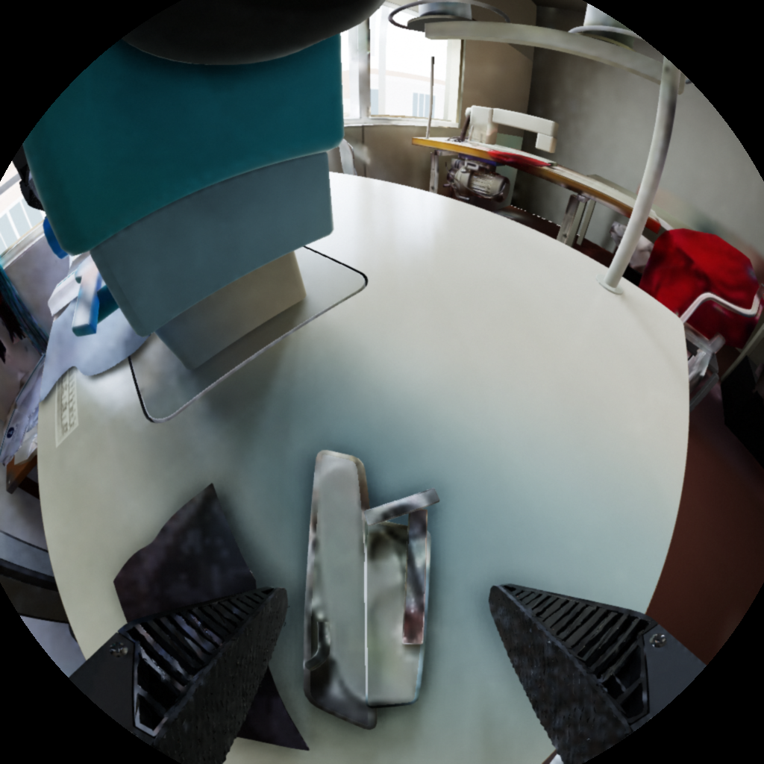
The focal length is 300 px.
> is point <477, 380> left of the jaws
Nope
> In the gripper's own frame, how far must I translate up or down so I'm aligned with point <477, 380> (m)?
Up by 0.074 metres
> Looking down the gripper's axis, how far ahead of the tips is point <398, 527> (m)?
Around 0.014 metres
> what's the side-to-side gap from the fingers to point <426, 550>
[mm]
Right by 13 millimetres
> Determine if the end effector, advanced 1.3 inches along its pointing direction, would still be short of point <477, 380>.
Yep
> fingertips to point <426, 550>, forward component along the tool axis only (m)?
Around 0.007 metres
